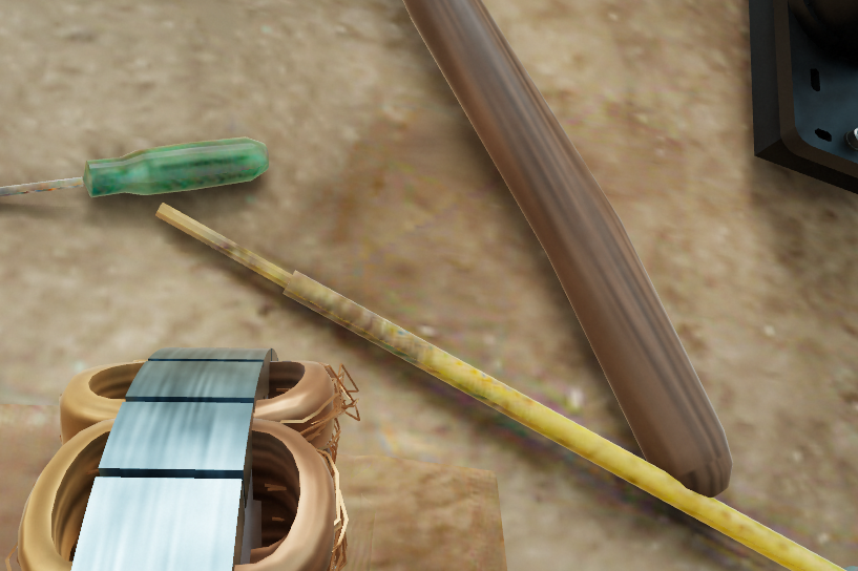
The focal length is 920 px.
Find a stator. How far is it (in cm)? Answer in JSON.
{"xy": [215, 456], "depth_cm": 14.1}
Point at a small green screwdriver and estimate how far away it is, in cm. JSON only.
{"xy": [214, 168], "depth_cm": 39.6}
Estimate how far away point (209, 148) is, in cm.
39.7
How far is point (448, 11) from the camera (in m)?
0.455
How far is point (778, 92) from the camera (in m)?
0.488
